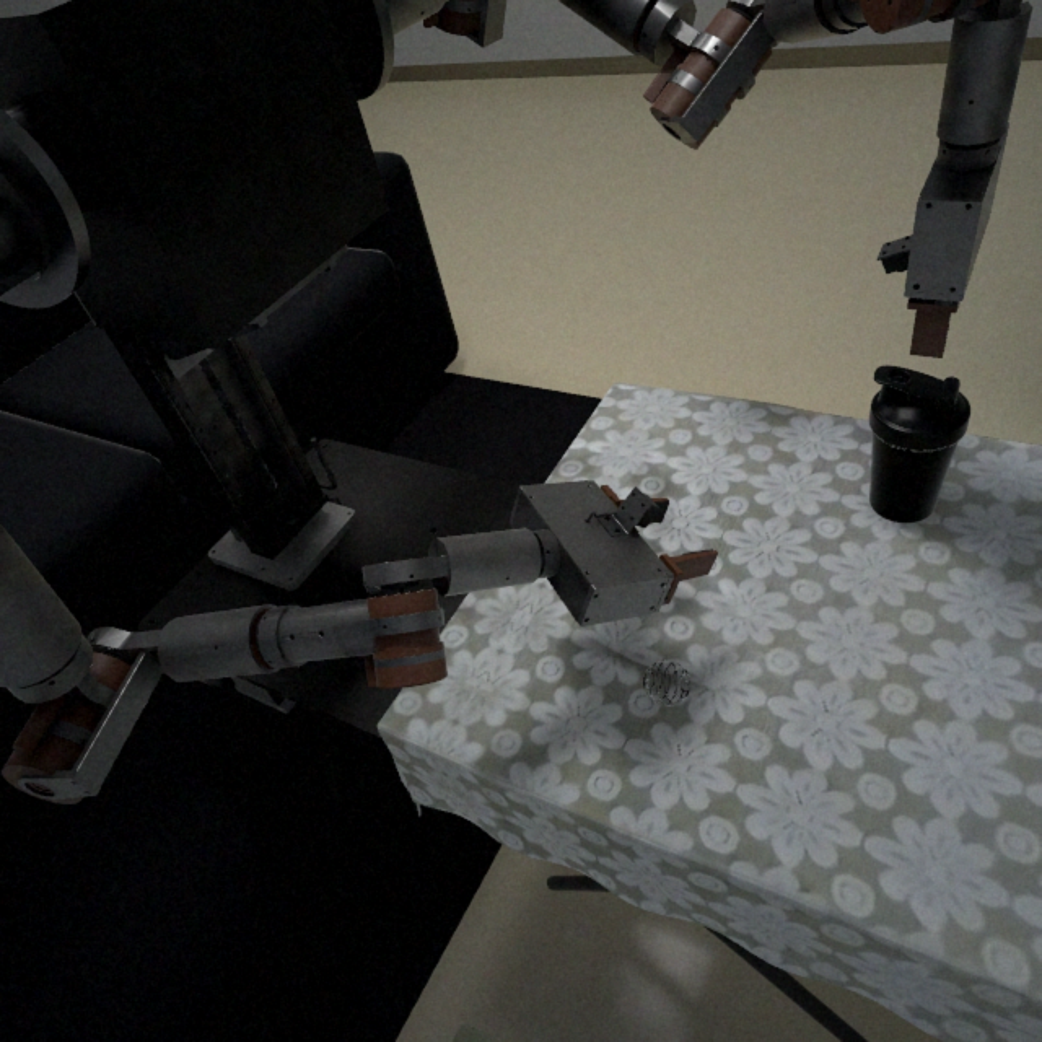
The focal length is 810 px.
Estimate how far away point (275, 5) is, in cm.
72.4
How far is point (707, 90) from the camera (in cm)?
78.9
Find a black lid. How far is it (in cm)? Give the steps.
Pixel: (910, 414)
Opposite edges: (913, 450), (925, 374)
Size in the image = sqrt((925 - 913)^2 + (450 - 374)^2) = 77 px
Physical size: about 7.5 cm
Distance = focal length * physical size / size in the image = 810 * 7.5 / 77 = 78.9 cm
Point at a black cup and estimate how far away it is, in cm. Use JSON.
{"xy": [907, 494], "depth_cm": 84.3}
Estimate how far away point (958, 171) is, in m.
0.63
